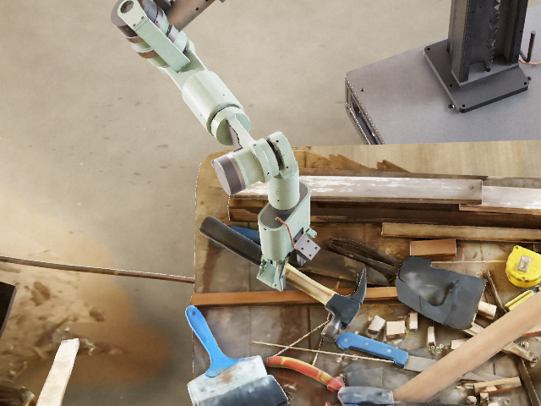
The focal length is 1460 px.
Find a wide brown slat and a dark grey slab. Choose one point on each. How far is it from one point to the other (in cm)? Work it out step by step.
Wide brown slat: pixel (457, 368), depth ≈ 225.4 cm
Dark grey slab: pixel (439, 304), depth ≈ 231.6 cm
Difference in the image plane ≈ 9.6 cm
Depth difference = 231.6 - 225.4 = 6.2 cm
Distance = √(difference in the image plane² + depth difference²) = √(9.6² + 6.2²) = 11.4 cm
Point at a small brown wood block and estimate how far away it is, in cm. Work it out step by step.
Location: (438, 249)
Edge pixels: (410, 250), (456, 248)
Size in pixels = √((456 - 410)² + (250 - 248)²) = 46 px
Actual size ≈ 7.4 cm
Depth = focal length · actual size / size in pixels = 1460 · 7.4 / 46 = 234.9 cm
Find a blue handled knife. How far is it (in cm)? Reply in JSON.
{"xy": [356, 339], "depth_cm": 229.4}
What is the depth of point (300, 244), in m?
2.240
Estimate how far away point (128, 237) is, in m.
3.446
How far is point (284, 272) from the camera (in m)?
2.285
